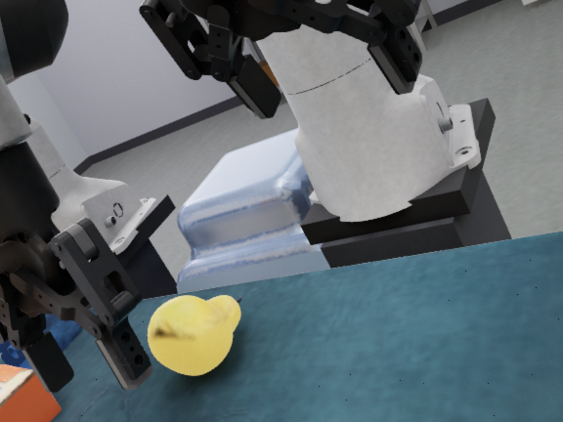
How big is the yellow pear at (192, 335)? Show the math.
Actual span ≈ 7.5 cm
Edge pixels: (147, 335), (232, 335)
Span in pixels = 232 - 147 = 85 px
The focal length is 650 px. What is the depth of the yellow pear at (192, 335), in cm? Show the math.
Depth = focal length × actual span / span in pixels = 650 × 7.5 / 85 = 57.4 cm
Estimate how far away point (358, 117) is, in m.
0.610
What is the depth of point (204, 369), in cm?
56.1
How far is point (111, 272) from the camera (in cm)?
37.5
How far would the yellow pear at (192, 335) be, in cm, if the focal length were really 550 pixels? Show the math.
Depth = focal length × actual span / span in pixels = 550 × 7.5 / 85 = 48.5 cm
